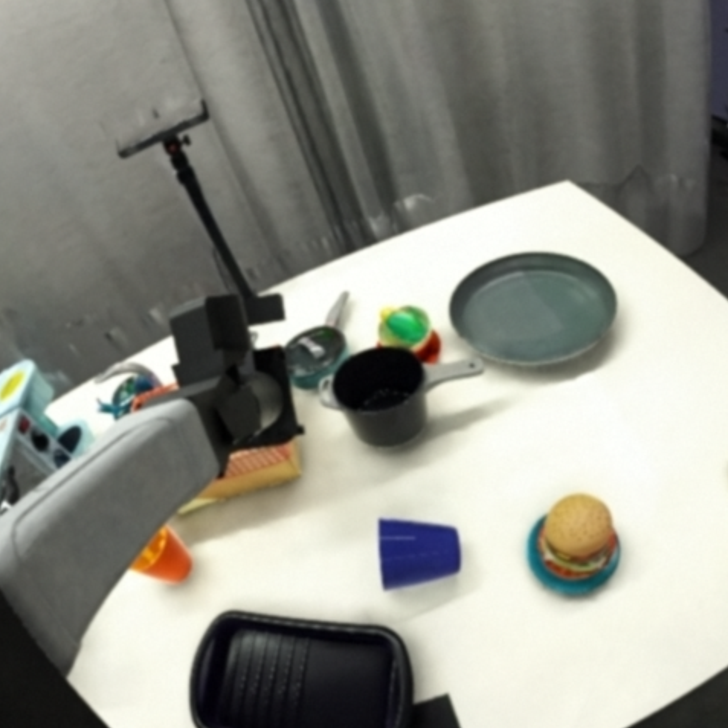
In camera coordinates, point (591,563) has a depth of 38.8 centimetres.
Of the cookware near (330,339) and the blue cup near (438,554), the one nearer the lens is the blue cup.
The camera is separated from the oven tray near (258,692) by 43.0 centimetres.
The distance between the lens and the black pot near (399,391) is 66.5 centimetres.
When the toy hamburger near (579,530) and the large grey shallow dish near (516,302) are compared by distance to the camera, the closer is the toy hamburger.
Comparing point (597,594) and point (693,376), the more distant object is point (693,376).
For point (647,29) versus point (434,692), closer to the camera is point (434,692).
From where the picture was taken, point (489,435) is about 57.5 centimetres away.
